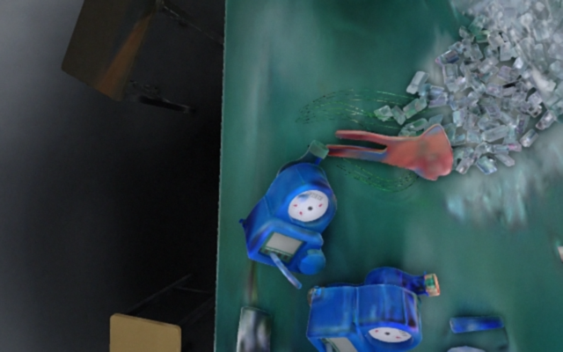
Query: Give me the range from the camera to the blue bar at (x=490, y=322). Use centimetres. No need to be exact. Say it as you would aloud.
Result: fifty-three centimetres
Query: What's the range from the camera to the stool at (x=129, y=332)? Use centimetres. No need to be exact. Say it as you would aloud.
Result: one hundred eleven centimetres
Query: Is the blue meter at (x=290, y=215) nearer to the camera than the spot at (x=98, y=75), or the other way round?
Result: the blue meter at (x=290, y=215)
Query: In this picture, how far from the camera is the red pliers at (x=435, y=142)? Use centimetres. No need to be exact. Say it as you would aloud.
Result: fifty-two centimetres
Query: Does the spot at (x=320, y=289) fall at a range of less than 20 centimetres from the camera?
Result: no
